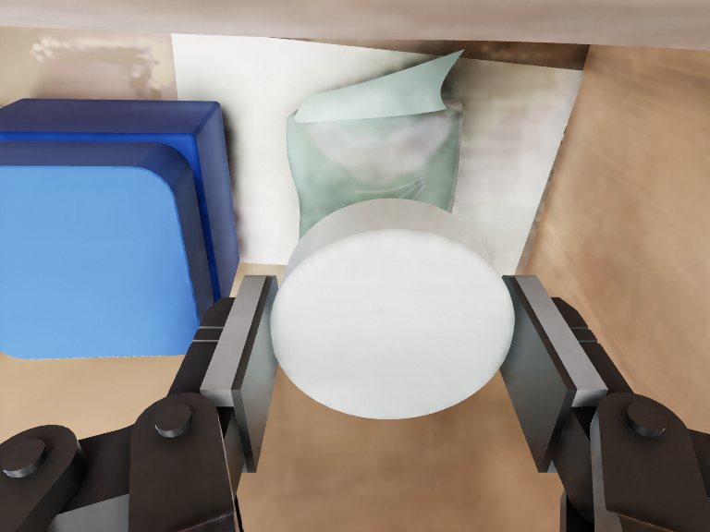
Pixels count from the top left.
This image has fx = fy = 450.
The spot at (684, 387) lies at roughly 11.3 centimeters from the camera.
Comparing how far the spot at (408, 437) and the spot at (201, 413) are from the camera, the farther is the spot at (408, 437).
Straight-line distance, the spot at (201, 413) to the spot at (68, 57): 13.7 centimeters.
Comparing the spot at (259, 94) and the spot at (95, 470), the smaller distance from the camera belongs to the spot at (95, 470).
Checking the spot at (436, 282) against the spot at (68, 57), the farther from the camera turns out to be the spot at (68, 57).
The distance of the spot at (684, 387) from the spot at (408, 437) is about 7.8 centimeters.
